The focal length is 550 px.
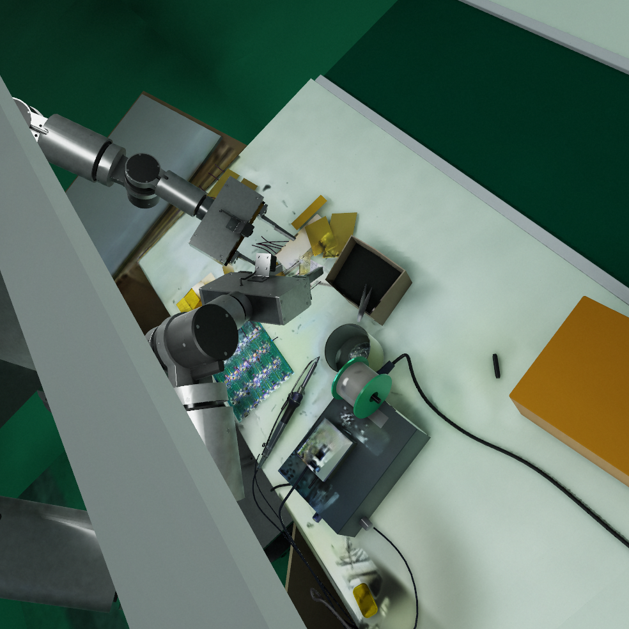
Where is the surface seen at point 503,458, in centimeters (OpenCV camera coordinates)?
(27.6, 21.1, 80.1)

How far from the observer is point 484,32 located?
1.116 m

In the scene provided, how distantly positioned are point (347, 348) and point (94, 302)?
588mm

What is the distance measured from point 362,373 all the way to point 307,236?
0.407 m

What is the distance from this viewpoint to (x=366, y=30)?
244.5cm

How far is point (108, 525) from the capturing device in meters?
0.361

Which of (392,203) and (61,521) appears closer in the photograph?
(61,521)

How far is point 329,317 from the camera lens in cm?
102.8

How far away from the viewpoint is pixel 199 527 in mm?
329

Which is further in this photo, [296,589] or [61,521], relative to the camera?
[296,589]

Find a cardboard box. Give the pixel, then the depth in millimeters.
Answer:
(386,276), 966 millimeters

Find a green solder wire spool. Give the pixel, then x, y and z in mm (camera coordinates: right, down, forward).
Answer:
(345,383), at (46, 101, 804)

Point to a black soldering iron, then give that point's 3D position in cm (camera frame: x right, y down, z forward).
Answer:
[295, 403], at (-3.4, 15.7, 97.0)

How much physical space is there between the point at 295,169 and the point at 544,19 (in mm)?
565

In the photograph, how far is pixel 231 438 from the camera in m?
0.606

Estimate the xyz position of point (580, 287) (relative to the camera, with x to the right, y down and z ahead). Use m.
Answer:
(0.407, -0.041, 0.840)

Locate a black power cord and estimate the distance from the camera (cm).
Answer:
(388,364), 88.8 cm

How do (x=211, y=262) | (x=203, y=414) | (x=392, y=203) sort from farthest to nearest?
(x=211, y=262) > (x=392, y=203) > (x=203, y=414)

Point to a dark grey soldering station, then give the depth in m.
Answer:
(331, 452), 0.816 m

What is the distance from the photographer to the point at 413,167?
3.498 ft

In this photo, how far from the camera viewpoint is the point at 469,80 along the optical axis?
1.089 metres

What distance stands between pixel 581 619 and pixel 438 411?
0.321 m
